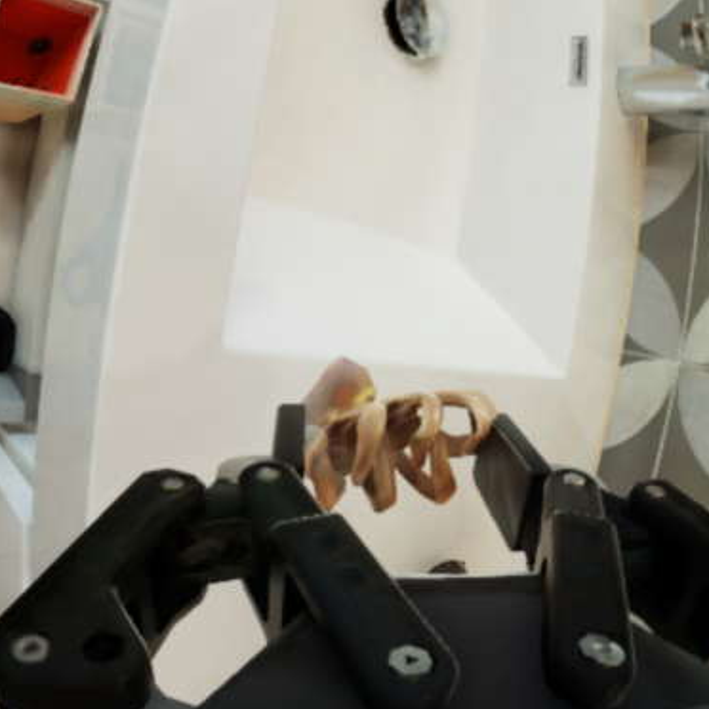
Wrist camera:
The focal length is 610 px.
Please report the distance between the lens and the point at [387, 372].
313 millimetres.
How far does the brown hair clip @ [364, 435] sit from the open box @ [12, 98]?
318 millimetres.
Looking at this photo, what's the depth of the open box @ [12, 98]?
309 millimetres.
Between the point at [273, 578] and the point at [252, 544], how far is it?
17 millimetres.
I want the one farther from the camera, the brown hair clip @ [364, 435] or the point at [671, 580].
The brown hair clip @ [364, 435].
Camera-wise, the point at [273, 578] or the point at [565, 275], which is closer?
The point at [273, 578].
